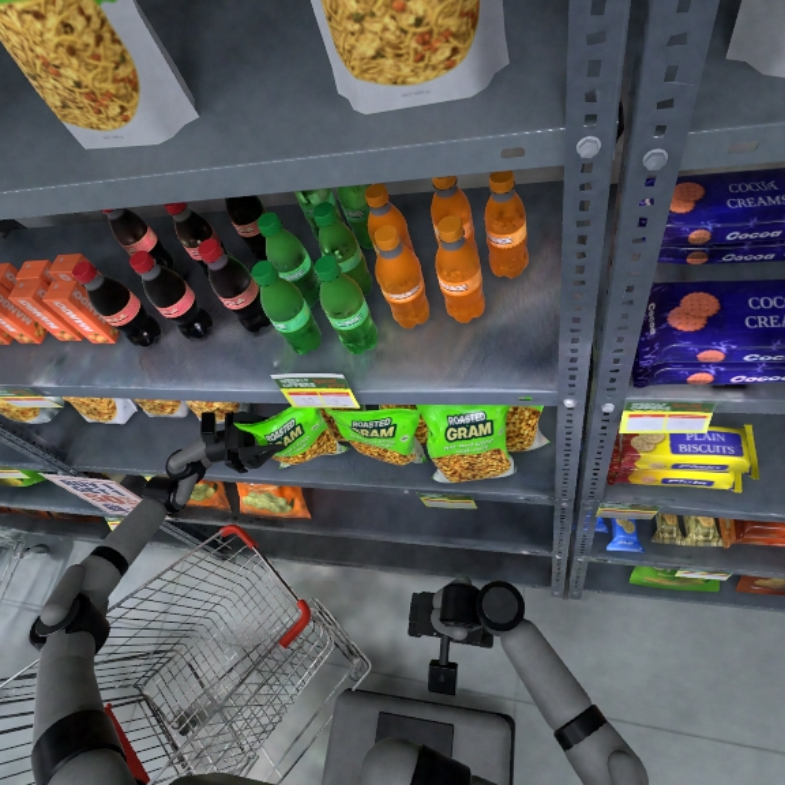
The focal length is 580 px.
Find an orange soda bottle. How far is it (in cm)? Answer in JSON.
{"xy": [468, 293], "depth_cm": 75.4}
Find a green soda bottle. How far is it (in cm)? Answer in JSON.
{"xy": [345, 292], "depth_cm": 72.9}
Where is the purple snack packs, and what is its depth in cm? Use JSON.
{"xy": [728, 322], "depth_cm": 65.0}
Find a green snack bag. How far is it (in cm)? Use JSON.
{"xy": [305, 446], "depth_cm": 107.4}
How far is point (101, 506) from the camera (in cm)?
162.9
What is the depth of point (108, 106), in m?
0.499
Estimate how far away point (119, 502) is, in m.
1.556
